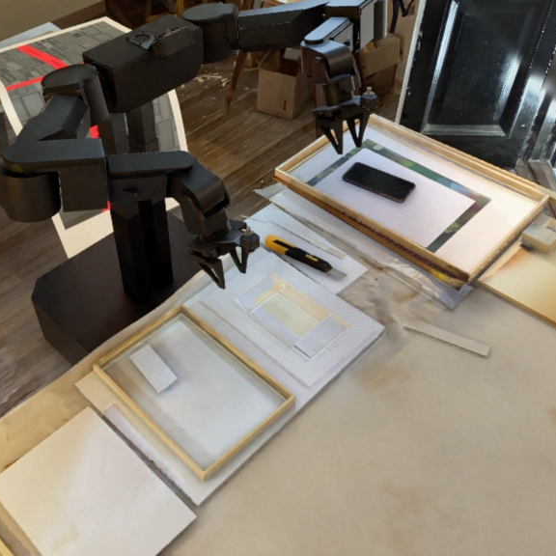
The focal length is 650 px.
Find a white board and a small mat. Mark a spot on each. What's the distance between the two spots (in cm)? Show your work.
White board: at (128, 504), depth ≈ 95.4 cm
Small mat: at (317, 329), depth ≈ 117.9 cm
Difference in the image plane ≈ 40.2 cm
Depth difference = 117.9 − 95.4 = 22.5 cm
Straight-line distance = √(difference in the image plane² + depth difference²) = √(40.2² + 22.5²) = 46.1 cm
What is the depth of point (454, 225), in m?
1.34
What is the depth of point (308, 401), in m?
1.08
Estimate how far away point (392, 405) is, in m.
1.07
